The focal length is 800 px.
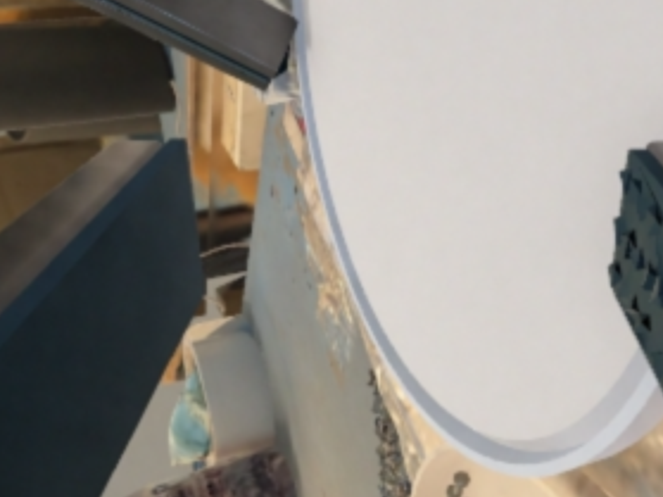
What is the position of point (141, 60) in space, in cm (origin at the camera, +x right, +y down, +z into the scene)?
(-15.9, -15.9, 69.0)

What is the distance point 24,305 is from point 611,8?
87mm

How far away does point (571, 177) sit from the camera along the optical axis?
124mm

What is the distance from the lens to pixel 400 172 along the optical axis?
0.189 metres

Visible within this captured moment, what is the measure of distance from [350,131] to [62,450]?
0.544 feet

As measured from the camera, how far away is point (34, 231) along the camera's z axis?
70mm

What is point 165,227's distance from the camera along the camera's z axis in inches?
3.36

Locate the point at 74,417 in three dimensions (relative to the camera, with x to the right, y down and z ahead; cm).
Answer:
(-2.0, 1.3, 6.3)

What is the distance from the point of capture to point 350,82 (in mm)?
211

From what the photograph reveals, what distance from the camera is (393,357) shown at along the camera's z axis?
0.717 feet

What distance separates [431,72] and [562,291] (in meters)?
0.056

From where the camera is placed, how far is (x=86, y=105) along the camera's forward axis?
694 mm

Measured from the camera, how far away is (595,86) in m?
0.114

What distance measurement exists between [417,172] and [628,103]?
2.93 inches

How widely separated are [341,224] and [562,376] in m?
0.115

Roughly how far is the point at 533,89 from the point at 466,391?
0.075 m

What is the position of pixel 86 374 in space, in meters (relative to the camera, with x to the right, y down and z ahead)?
(-0.019, 0.010, 0.065)

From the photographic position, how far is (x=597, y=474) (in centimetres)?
18.7
